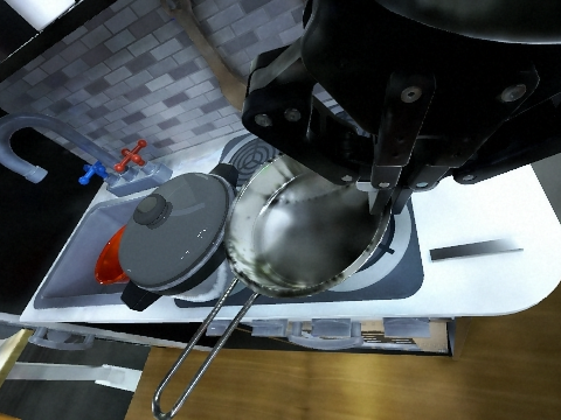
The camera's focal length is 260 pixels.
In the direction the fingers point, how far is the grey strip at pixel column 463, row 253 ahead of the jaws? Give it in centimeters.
4.0 cm
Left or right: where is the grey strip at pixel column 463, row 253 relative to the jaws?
Right
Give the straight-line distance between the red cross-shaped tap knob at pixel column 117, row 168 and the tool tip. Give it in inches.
15.7 in
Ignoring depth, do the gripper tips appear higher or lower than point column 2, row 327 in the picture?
Higher
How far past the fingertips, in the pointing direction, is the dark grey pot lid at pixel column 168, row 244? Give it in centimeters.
5.0 cm
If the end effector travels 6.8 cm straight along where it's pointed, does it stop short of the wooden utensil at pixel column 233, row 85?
Yep
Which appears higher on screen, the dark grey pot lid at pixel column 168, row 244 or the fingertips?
The fingertips
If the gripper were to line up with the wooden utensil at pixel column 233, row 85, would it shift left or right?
Left
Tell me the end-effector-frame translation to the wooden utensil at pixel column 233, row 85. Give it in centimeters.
Left: 15.4 cm, up: 21.2 cm, forward: 9.2 cm
